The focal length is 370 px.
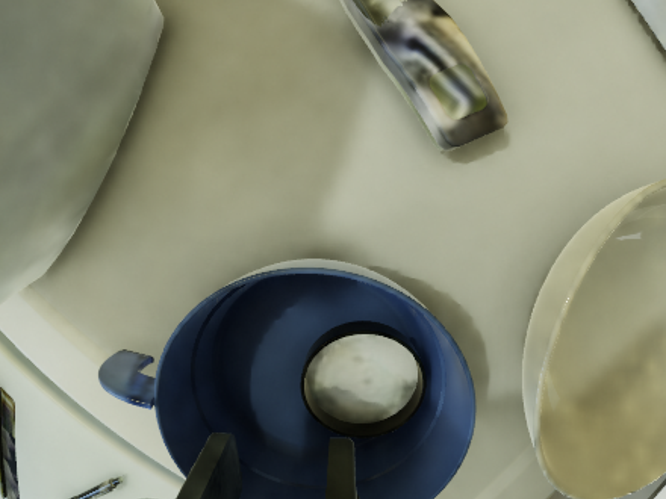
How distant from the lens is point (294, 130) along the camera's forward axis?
0.470 ft

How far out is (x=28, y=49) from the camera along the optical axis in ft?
0.207

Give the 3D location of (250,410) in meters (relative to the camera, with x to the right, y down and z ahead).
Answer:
(-0.039, 0.074, 0.156)

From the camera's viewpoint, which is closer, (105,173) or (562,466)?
(562,466)

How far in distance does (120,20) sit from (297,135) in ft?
0.275

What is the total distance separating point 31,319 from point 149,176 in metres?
0.112

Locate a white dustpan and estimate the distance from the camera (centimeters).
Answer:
(647, 0), 11.5 centimeters

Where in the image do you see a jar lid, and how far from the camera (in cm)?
[342,392], 14.9 cm

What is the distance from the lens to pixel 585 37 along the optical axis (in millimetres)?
133

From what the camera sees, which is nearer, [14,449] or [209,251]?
[209,251]

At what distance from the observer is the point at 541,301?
0.374 ft

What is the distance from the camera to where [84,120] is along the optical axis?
0.347 ft

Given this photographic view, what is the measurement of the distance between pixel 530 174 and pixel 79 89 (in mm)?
177

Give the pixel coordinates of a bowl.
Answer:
[601,384]

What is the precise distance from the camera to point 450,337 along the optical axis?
98mm

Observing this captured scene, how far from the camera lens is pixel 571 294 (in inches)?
3.67

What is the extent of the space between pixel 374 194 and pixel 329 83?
0.050 m

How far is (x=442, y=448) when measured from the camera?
11.9 centimetres

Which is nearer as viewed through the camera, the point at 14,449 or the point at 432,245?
the point at 432,245

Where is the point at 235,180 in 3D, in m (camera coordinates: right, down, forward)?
(-0.040, -0.029, 0.146)
